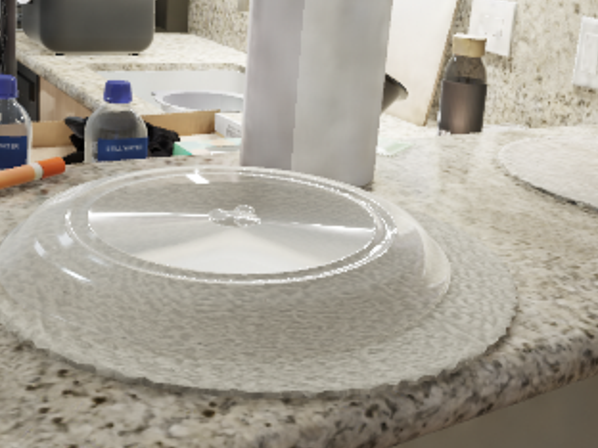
Seen from the camera, the spot at (353, 115) lies at a depth of 79.8 centimetres.
The camera is separated from the round plate at pixel (150, 265) by 54.5 centimetres.
The segment joining the woven placemat at pixel (451, 341) and the round plate at pixel (150, 265) has a length of 19.6 centimetres.
